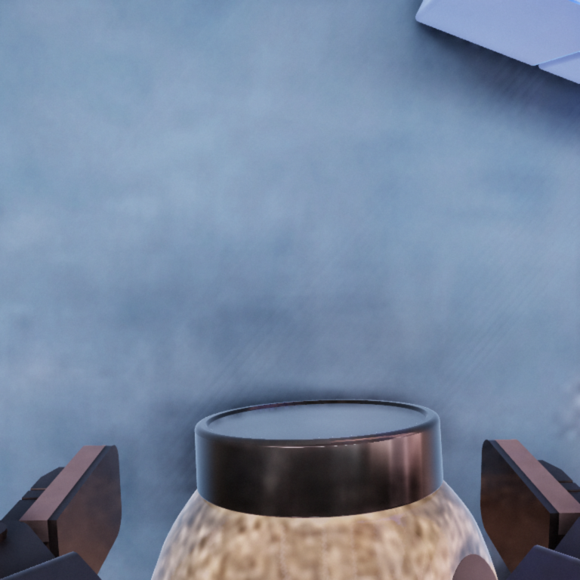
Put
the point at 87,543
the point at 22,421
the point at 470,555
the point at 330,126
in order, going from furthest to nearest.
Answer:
the point at 22,421 → the point at 330,126 → the point at 470,555 → the point at 87,543

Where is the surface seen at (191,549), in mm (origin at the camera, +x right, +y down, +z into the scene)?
(-23, 61, 143)

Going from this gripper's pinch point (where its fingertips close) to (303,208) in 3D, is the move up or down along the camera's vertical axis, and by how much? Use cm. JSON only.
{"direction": "up", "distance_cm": 6.9}

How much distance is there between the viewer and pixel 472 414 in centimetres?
20.0

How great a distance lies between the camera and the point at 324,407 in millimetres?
186

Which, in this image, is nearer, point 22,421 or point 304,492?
point 304,492

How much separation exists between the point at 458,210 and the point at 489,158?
0.058ft

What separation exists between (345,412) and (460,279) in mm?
55

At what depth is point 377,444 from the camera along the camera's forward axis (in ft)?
0.443

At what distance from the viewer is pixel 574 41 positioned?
0.139 meters

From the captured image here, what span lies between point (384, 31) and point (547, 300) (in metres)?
0.095

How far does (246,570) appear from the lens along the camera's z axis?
0.429ft

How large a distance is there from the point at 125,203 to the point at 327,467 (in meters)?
0.100

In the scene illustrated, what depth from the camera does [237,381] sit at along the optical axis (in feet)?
0.645

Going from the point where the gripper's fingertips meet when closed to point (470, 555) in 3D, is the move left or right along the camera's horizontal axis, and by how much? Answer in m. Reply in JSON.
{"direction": "right", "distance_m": 0.042}

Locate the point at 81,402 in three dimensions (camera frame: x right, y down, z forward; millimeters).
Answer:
(-68, 37, 198)

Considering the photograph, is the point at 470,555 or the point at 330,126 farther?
the point at 330,126

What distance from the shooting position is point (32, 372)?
7.71 inches

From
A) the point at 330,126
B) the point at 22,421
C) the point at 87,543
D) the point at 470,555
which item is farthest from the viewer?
the point at 22,421

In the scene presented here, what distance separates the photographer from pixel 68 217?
0.604 ft

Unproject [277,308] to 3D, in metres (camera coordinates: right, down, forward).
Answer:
(-0.004, 0.006, 0.191)

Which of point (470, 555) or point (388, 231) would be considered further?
point (388, 231)

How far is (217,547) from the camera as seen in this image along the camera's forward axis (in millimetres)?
138

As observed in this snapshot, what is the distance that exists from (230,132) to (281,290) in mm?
50

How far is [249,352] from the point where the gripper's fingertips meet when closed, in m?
0.054

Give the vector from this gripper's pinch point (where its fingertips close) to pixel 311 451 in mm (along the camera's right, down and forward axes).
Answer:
(2, -9, -17)

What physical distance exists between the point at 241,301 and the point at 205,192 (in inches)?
1.40
